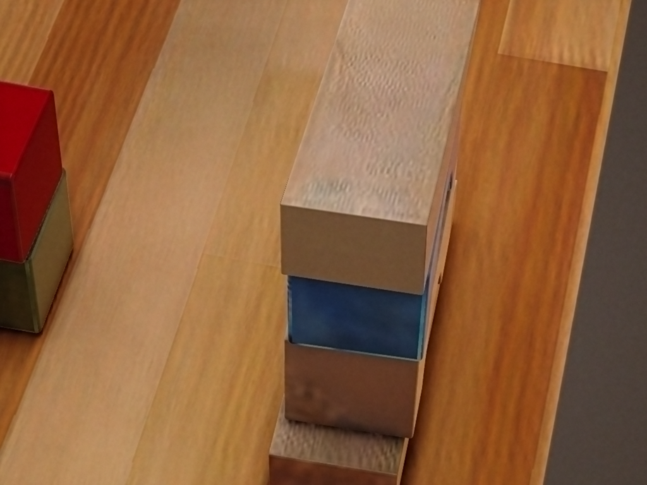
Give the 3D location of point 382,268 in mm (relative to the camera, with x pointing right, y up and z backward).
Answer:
(12, -5, -399)

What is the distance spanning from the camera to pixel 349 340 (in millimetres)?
426

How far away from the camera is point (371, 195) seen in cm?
39.3

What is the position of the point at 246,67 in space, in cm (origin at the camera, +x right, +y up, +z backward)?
(-2.1, 4.8, -55.0)

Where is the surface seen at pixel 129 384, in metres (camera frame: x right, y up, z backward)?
(-0.046, -0.034, -0.480)

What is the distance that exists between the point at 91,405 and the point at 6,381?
0.071 ft

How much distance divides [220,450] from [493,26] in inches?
6.29

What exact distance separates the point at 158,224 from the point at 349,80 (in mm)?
103

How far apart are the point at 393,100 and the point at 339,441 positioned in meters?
0.081

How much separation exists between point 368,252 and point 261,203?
12.5cm

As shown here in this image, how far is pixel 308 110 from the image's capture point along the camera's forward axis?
1.773 feet

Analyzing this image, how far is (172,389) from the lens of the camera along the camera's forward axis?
479 millimetres

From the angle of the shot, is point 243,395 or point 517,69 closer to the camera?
point 243,395

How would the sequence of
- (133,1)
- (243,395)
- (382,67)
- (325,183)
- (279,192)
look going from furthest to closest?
1. (133,1)
2. (279,192)
3. (243,395)
4. (382,67)
5. (325,183)

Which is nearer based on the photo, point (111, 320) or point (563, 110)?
point (111, 320)

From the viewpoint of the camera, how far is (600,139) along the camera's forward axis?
53.5 centimetres

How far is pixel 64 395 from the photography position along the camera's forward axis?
1.567 feet

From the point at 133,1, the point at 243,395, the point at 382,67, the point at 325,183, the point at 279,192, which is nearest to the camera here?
the point at 325,183

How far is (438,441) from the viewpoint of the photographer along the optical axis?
47.1 centimetres

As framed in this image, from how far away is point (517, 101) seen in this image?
0.544 metres

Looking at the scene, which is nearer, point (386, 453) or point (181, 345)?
point (386, 453)

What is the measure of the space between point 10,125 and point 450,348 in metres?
0.119

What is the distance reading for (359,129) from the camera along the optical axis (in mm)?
412
